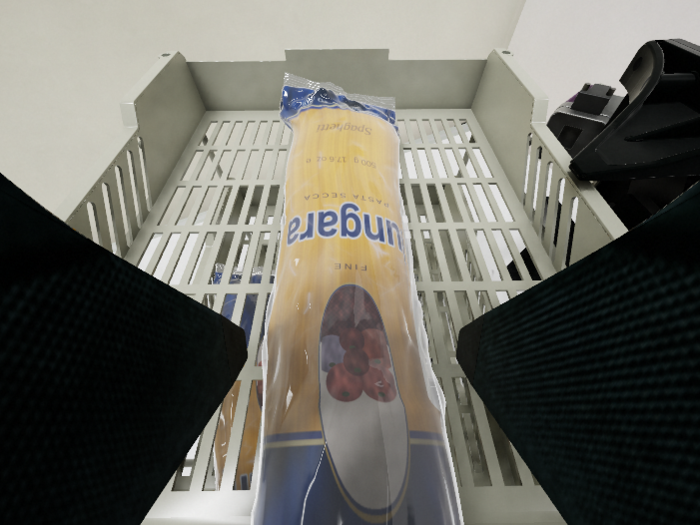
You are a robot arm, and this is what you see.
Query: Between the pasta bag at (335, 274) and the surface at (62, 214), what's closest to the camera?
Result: Pretty sure it's the pasta bag at (335, 274).
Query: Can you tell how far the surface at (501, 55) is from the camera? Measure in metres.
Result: Roughly 0.196 m from the viewpoint.
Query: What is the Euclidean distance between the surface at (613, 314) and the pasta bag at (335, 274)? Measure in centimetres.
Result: They're about 7.3 cm apart.
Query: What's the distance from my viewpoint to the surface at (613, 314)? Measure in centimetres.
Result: It's about 4.1 cm away.
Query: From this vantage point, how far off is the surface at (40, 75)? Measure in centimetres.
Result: I'd say 29.4 cm.
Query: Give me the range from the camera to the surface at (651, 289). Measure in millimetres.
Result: Around 37 mm.
